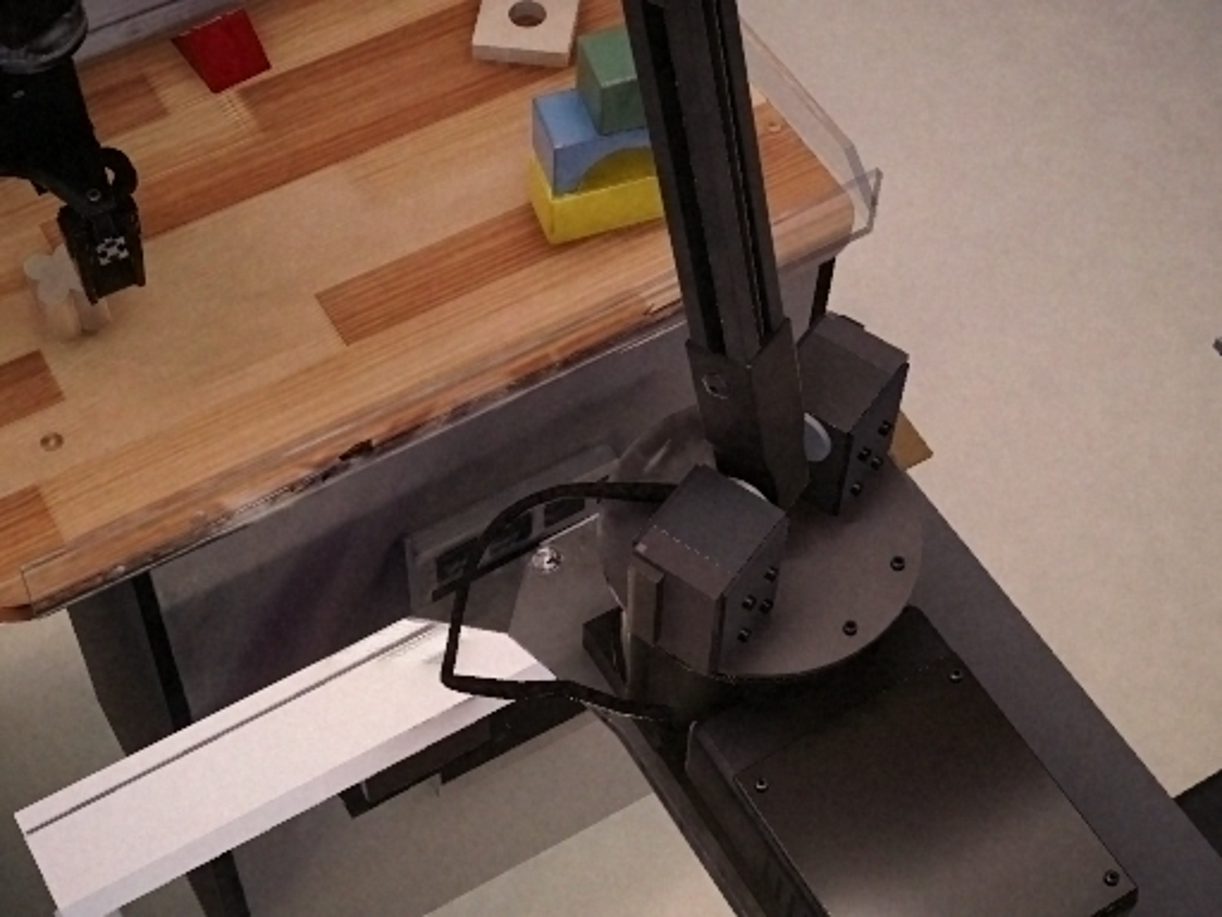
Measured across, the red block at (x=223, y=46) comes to 3.1 centimetres.
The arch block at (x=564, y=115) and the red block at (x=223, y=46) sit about 17.7 centimetres from each other.
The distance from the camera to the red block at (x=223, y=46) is 89.4 centimetres.
